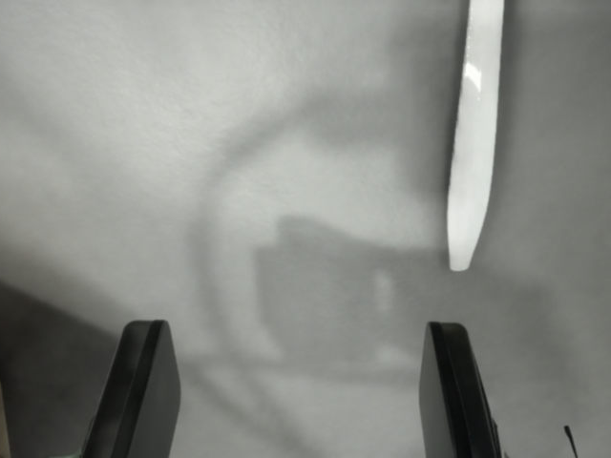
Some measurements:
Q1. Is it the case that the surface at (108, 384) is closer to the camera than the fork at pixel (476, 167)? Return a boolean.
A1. true

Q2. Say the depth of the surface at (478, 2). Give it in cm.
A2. 12.4 cm

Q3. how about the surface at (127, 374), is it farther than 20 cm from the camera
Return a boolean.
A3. false

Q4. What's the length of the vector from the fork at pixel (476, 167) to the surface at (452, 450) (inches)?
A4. 2.8 in

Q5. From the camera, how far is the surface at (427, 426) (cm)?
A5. 11.9 cm

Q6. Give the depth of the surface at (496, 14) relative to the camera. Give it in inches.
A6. 4.9 in

